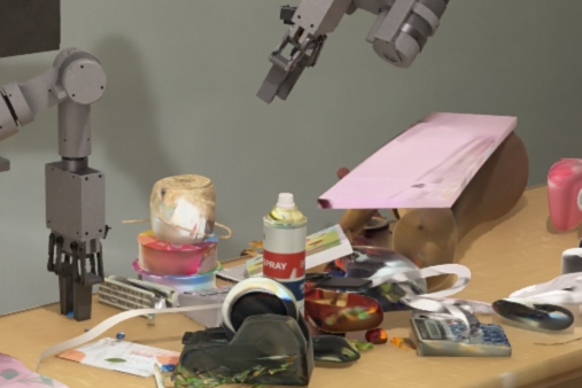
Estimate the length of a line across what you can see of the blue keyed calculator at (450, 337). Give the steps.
Actual span ~ 13.3 cm
Endpoints: (413, 337), (507, 337)
Span in pixels = 507 - 413 = 94 px
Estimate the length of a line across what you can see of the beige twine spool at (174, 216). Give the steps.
Actual span ~ 9.8 cm
Endpoints: (168, 177), (179, 243)
Span in pixels = sqrt((179 - 168)**2 + (243 - 177)**2) = 67 px
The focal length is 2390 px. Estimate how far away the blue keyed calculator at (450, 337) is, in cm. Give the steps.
Depth = focal length * actual span / span in pixels = 2390 * 13.3 / 94 = 338.2 cm
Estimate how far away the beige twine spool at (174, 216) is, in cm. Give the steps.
Depth = focal length * actual span / span in pixels = 2390 * 9.8 / 67 = 349.6 cm
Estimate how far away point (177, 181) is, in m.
3.46
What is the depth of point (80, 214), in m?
3.31
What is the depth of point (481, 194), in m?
3.73
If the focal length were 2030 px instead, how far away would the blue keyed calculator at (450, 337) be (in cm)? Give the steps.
Depth = focal length * actual span / span in pixels = 2030 * 13.3 / 94 = 287.2 cm
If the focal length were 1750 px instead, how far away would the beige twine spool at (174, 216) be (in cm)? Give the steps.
Depth = focal length * actual span / span in pixels = 1750 * 9.8 / 67 = 256.0 cm
